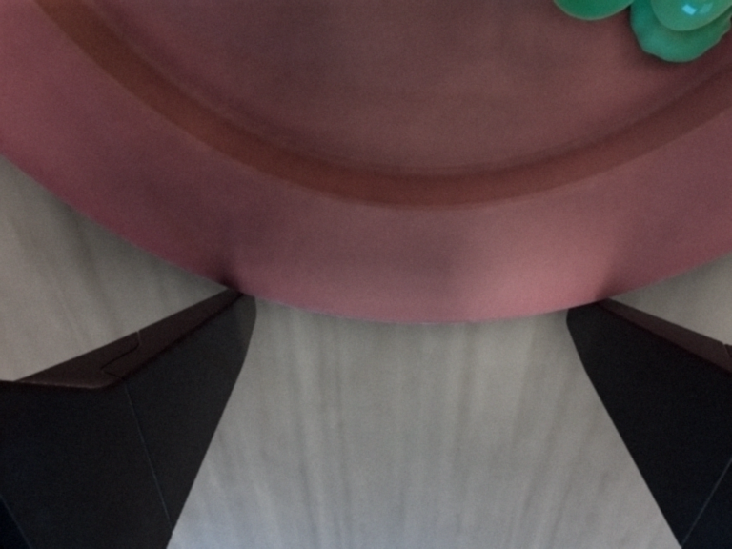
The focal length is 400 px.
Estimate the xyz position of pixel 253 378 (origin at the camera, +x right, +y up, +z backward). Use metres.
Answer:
(-0.038, -0.035, -0.134)

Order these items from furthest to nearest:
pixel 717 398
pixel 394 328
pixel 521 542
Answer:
pixel 521 542
pixel 394 328
pixel 717 398

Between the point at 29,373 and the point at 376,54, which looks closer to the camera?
the point at 376,54

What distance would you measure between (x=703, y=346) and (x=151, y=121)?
0.117m

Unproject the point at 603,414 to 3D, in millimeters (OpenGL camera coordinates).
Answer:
(80, -47, -135)

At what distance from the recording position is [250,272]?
99 millimetres

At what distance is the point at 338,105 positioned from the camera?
88 mm

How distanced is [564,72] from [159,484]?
11.1 centimetres

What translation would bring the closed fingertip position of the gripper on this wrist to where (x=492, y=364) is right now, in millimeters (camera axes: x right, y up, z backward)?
(27, -20, -15)

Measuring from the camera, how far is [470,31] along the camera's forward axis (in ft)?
0.263

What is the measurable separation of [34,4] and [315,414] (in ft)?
0.416

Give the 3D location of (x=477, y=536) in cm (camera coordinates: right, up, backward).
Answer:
(4.6, -11.0, -16.9)

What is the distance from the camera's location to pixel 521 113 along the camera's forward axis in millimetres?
87

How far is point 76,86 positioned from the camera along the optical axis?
0.269 ft

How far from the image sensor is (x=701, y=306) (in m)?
0.115

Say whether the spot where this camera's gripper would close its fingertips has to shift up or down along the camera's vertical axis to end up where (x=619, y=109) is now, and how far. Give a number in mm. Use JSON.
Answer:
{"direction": "up", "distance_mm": 44}

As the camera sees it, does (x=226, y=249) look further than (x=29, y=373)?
No

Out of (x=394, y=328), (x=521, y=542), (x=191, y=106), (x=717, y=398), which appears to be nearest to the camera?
(x=717, y=398)

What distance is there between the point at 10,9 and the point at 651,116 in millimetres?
129

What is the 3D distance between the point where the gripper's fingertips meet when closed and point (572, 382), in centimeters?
6.2

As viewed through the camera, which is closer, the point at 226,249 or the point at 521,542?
the point at 226,249

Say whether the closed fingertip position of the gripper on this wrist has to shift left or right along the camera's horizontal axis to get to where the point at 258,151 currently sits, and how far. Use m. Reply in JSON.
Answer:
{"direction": "left", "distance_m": 0.036}

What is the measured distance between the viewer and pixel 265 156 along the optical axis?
90mm

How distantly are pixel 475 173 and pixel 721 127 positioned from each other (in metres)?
0.048

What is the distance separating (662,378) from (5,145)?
143 mm

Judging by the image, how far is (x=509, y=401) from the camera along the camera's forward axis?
0.441 ft

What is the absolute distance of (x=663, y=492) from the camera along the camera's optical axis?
7.9 cm
